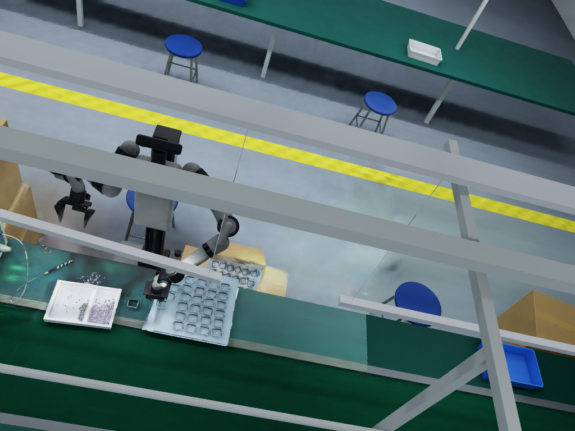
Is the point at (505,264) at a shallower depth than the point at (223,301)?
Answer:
yep
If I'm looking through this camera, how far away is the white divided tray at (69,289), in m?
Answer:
About 2.12 metres from the camera.
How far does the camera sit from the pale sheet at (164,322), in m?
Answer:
Approximately 2.11 metres.
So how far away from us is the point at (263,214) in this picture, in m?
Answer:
It's about 1.08 metres away.
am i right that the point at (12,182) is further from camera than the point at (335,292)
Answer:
nope
